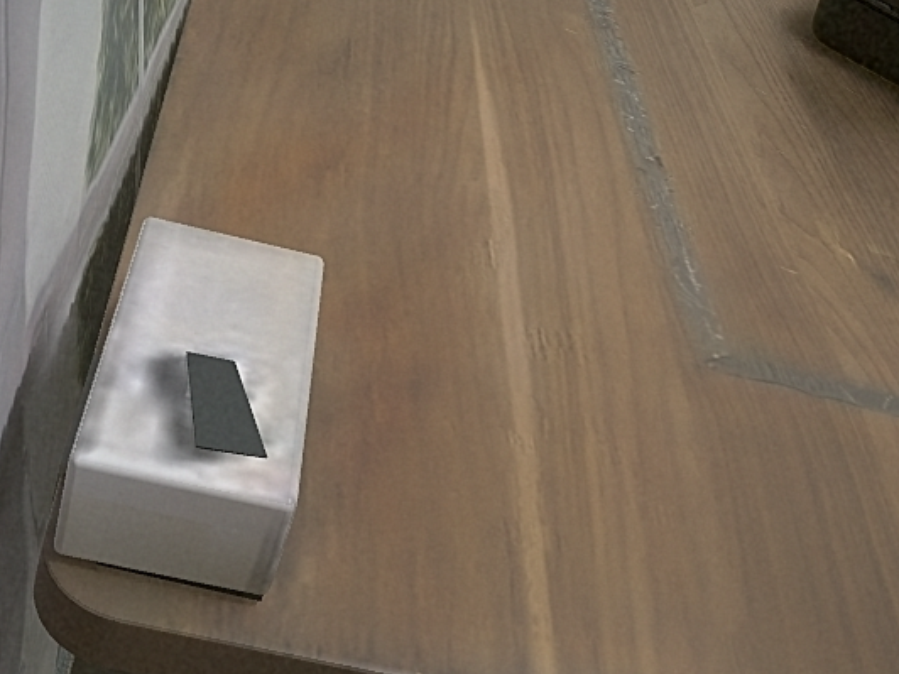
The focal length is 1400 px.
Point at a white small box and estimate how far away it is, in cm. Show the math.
Pixel: (222, 316)
Endpoints: (93, 383), (303, 433)
Span in the image = sqrt((303 - 93)^2 + (433 - 383)^2) = 216 px
Actual span: about 7.0 cm
Depth = focal length * actual span / span in the image = 1400 * 7.0 / 216 = 45.4 cm
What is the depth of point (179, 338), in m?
0.477
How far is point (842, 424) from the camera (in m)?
0.636
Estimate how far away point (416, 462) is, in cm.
53.3
